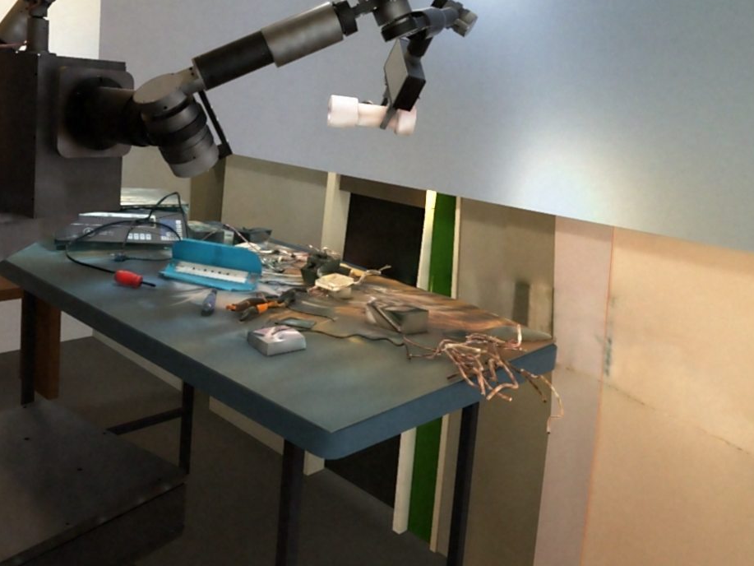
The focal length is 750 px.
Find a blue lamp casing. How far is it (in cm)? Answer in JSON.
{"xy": [221, 269], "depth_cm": 166.0}
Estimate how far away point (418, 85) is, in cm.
155.6
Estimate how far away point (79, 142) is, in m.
1.283
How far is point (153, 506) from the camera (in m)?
1.459
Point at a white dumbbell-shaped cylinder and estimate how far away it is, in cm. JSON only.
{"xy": [364, 115], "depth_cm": 166.9}
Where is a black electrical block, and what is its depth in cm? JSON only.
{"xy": [321, 267], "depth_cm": 166.3}
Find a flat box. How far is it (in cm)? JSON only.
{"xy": [285, 338], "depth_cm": 124.6}
